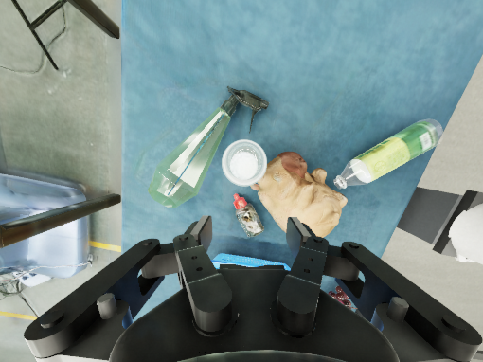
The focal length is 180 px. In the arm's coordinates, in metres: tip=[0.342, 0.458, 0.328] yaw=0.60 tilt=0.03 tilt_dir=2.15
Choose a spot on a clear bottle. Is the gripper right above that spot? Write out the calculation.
Clear bottle: pixel (396, 153)
Where the gripper would land: (247, 179)
Gap right in the picture ≈ 0.297 m
Gap up in the picture ≈ 0.064 m
Picture right, in the arm's axes = (cos(yaw), sin(yaw)) = (cos(0.60), sin(0.60)) = (0.825, 0.565)
Picture up, in the arm's axes = (-sin(yaw), cos(yaw)) = (-0.565, 0.825)
Move = gap right × picture right + gap up × picture up = 0.297 × (0.825, 0.565) + 0.064 × (-0.565, 0.825) = (0.209, 0.221) m
Goal = tip + move = (0.342, 0.458) + (0.209, 0.221) = (0.551, 0.679) m
Length of the move = √(0.209² + 0.221²) = 0.304 m
Lined up (within 0.02 m)? 0.304 ≥ 0.02, so no
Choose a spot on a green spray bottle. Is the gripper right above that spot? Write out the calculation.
Green spray bottle: pixel (169, 186)
Where the gripper would land: (247, 179)
Gap right in the picture ≈ -0.153 m
Gap up in the picture ≈ -0.003 m
Picture right, in the arm's axes = (cos(yaw), sin(yaw)) = (cos(0.60), sin(0.60)) = (0.825, 0.565)
Picture up, in the arm's axes = (-sin(yaw), cos(yaw)) = (-0.565, 0.825)
Move = gap right × picture right + gap up × picture up = -0.153 × (0.825, 0.565) + (-0.003) × (-0.565, 0.825) = (-0.125, -0.089) m
Goal = tip + move = (0.342, 0.458) + (-0.125, -0.089) = (0.217, 0.369) m
Length of the move = √((-0.125)² + (-0.089)²) = 0.153 m
Lined up (within 0.02 m)? 0.153 ≥ 0.02, so no
